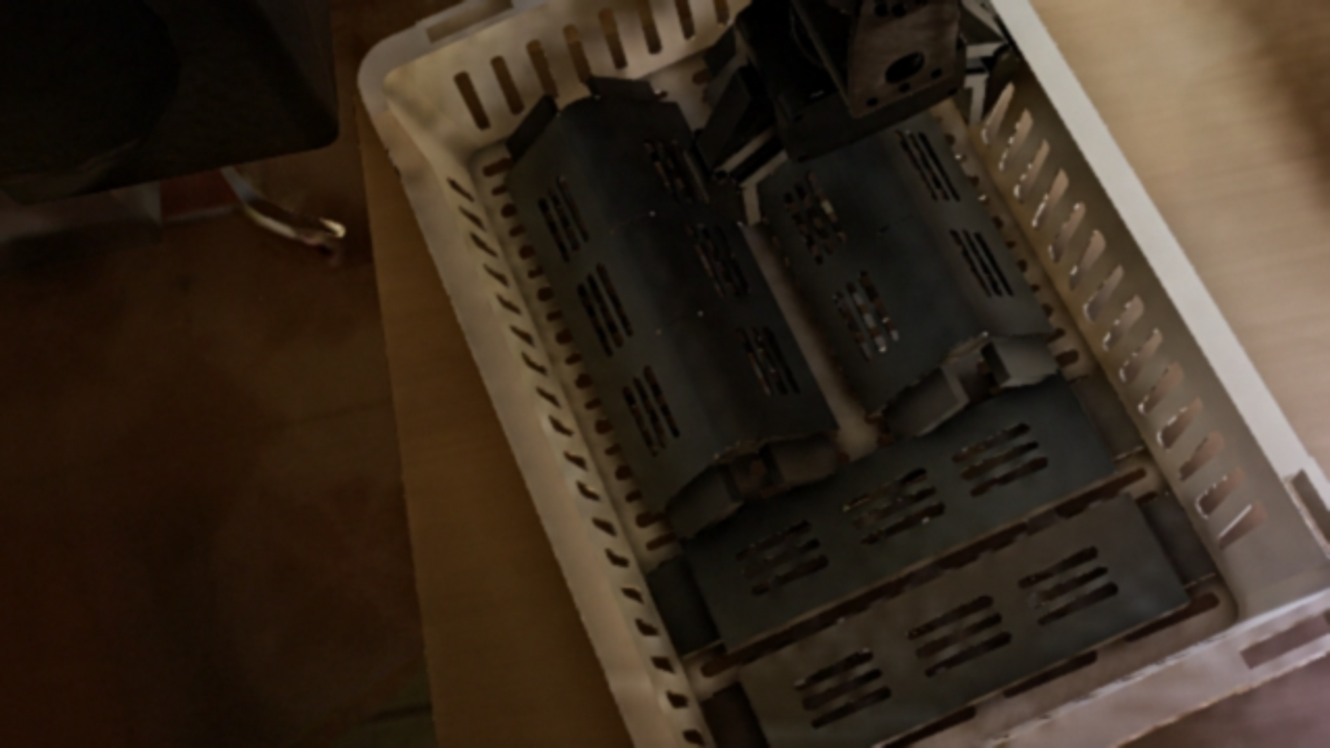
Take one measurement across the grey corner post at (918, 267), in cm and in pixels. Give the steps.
Real size ≈ 9.1 cm
Opposite edges: (818, 318), (995, 228)
Size in the image = sqrt((995 - 818)^2 + (318 - 228)^2) = 199 px
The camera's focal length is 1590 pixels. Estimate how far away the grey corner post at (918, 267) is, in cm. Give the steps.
Depth = focal length * real size / size in the image = 1590 * 9.1 / 199 = 72.7 cm
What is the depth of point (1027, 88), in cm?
69.3
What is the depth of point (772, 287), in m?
0.749
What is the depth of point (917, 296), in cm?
68.7
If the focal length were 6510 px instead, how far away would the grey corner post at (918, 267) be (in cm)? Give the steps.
Depth = focal length * real size / size in the image = 6510 * 9.1 / 199 = 297.7 cm
